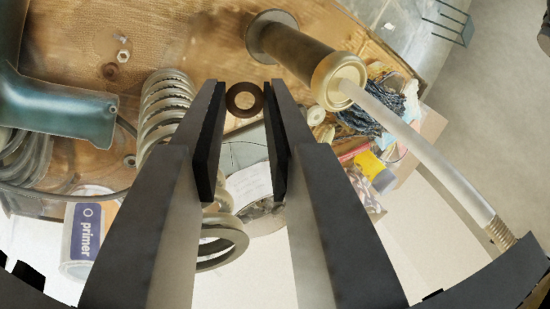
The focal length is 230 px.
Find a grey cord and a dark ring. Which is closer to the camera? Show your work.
Grey cord: pixel (90, 199), depth ≈ 21.8 cm
Dark ring: pixel (237, 113), depth ≈ 8.3 cm
Compare the depths: 8.3 < 21.8
Closer to the camera: dark ring
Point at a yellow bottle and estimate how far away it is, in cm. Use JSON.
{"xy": [363, 158], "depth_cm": 49.5}
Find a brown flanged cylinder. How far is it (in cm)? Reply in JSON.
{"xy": [281, 42], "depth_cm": 17.2}
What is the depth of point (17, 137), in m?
0.166
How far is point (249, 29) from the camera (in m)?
0.198
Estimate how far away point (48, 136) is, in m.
0.196
